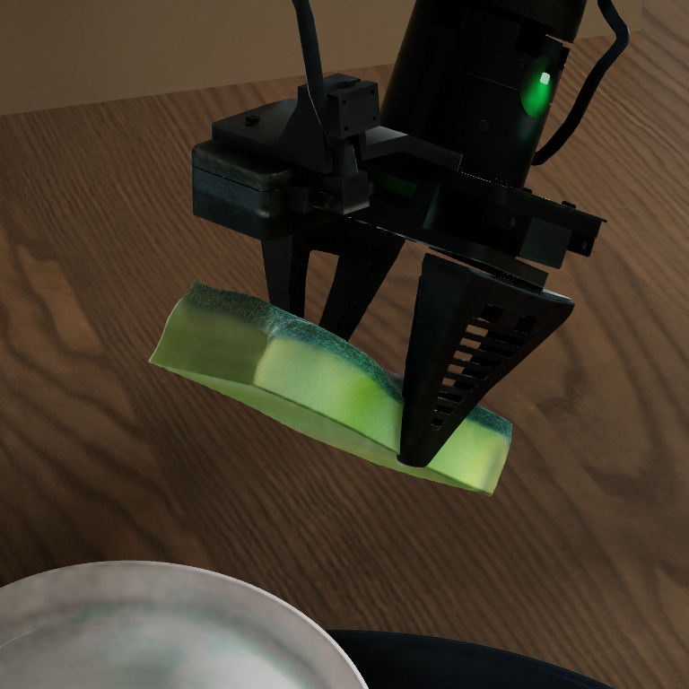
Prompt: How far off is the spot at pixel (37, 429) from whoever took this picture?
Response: Around 1180 mm.

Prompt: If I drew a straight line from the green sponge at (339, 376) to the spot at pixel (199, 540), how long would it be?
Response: Around 289 mm.

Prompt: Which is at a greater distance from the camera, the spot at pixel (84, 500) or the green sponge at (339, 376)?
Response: The spot at pixel (84, 500).

